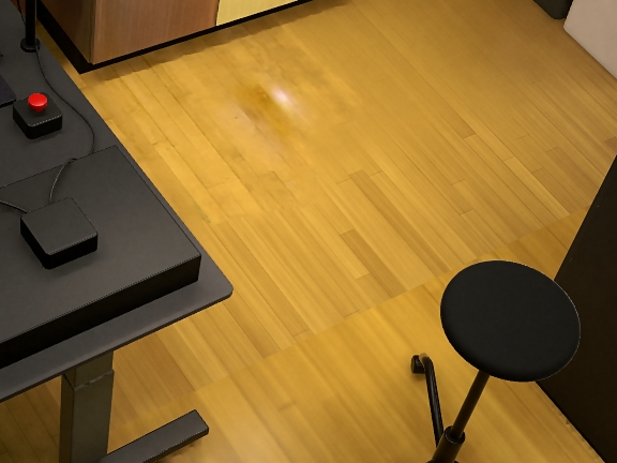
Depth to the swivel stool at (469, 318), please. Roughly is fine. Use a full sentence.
The distance from the camera to the swivel stool at (469, 318) is 9 ft.
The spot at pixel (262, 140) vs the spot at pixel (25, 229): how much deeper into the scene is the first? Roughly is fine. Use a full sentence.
The front-to-back separation from the spot at pixel (25, 229) back to the spot at pixel (262, 140) is 5 ft.
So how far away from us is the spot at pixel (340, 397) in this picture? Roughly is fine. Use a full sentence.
The range from the camera to the spot at pixel (340, 397) is 12 ft.
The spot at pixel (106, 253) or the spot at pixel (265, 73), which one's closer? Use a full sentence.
Weighing the spot at pixel (265, 73) against the spot at pixel (106, 253) for camera distance, the nearer is the spot at pixel (106, 253).
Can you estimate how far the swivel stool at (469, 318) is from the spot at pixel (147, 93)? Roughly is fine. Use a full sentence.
The actual distance between the spot at pixel (147, 93) and the swivel stool at (469, 318) is close to 6 ft.
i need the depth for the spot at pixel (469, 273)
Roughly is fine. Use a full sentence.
The spot at pixel (469, 273) is at a depth of 9 ft.
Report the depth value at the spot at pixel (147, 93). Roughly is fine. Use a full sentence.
Measured from the camera, the spot at pixel (147, 93) is 14 ft away.
